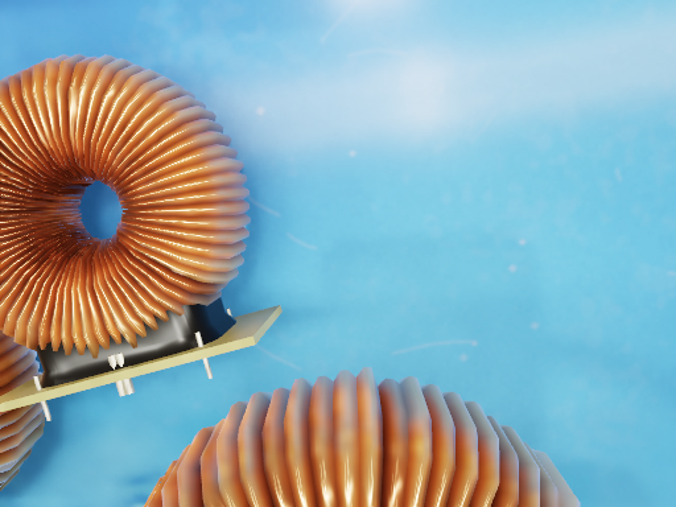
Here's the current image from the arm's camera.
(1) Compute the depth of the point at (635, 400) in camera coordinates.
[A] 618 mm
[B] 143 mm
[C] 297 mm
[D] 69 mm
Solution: B
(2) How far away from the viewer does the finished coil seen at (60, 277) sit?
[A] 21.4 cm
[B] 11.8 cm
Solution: B
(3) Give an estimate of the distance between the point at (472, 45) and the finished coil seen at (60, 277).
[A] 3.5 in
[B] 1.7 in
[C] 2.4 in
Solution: A
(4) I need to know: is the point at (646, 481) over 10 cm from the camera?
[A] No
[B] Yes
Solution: B
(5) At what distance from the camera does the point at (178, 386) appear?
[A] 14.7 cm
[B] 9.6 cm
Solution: A
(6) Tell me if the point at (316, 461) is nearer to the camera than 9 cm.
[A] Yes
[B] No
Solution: A
